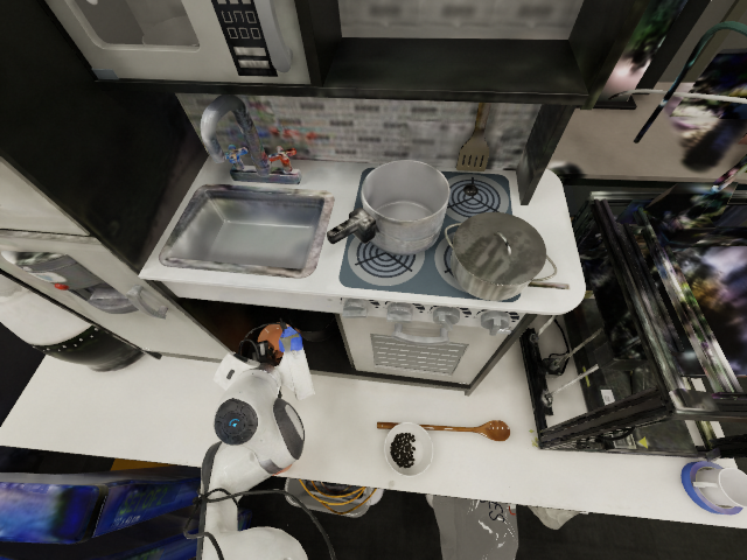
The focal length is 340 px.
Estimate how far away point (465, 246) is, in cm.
44.4
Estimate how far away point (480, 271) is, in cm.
42.3
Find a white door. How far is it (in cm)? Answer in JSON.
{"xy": [96, 294], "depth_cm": 65.8}
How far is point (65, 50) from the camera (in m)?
0.384
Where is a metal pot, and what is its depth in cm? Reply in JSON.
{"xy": [468, 279], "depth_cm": 44.1}
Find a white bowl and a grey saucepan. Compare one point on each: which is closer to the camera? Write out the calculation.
White bowl: at (425, 454), depth ≈ 82.0 cm
Grey saucepan: at (392, 214), depth ≈ 55.3 cm
Comparison: 55.3 < 82.0
Answer: grey saucepan
